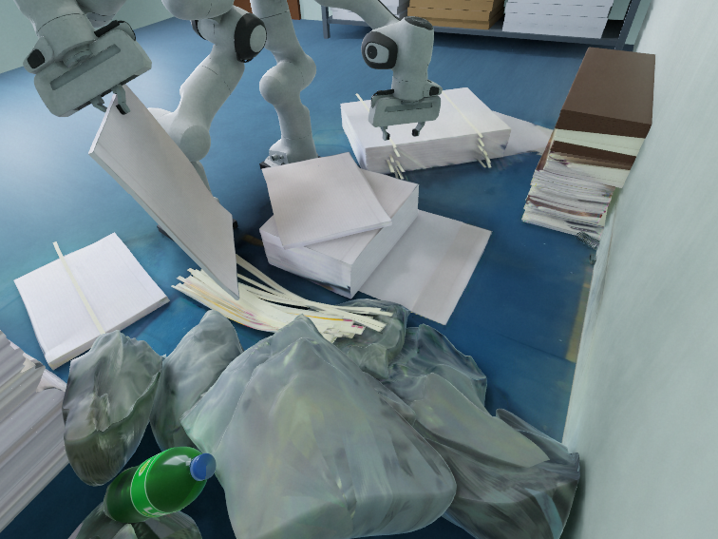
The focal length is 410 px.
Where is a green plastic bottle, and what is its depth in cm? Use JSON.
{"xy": [168, 488], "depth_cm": 53.4}
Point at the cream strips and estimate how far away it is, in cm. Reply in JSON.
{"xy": [275, 323], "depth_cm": 98.4}
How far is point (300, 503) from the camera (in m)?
0.503
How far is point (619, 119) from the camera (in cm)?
98.6
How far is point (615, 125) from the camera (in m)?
0.997
